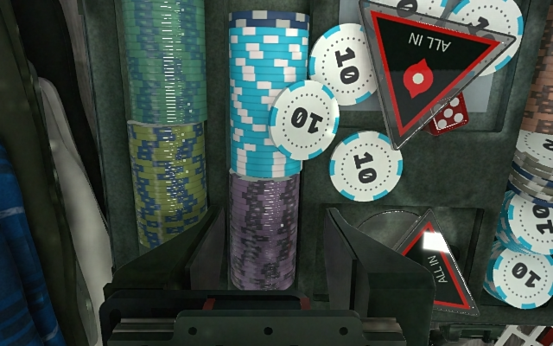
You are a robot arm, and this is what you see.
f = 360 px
Depth check: which is nearer the camera, the green poker chip roll at 153,63 or the white poker chip at 352,159? Tell me briefly.
Answer:
the green poker chip roll
is the light blue poker chip roll at 250,147 closer than 0.3 m to the camera
Return a boolean.
Answer:
true
Next: the triangular sign at 439,68 or the spot at pixel 346,108, which is closer to the camera? Answer in a sentence.
Answer:
The triangular sign at 439,68 is closer.
